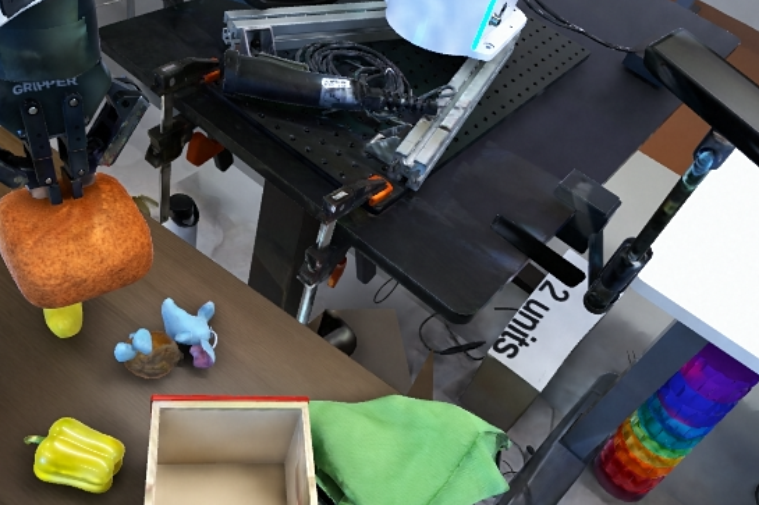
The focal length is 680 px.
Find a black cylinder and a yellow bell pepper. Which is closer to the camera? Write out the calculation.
Black cylinder: at (321, 91), depth ≈ 80.2 cm
Yellow bell pepper: at (81, 450), depth ≈ 50.9 cm
Depths: 50.9 < 80.2
Closer: yellow bell pepper
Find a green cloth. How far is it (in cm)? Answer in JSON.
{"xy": [365, 451], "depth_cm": 57.9}
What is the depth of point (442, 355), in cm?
157.6
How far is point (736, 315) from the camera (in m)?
0.801
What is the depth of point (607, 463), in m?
1.422
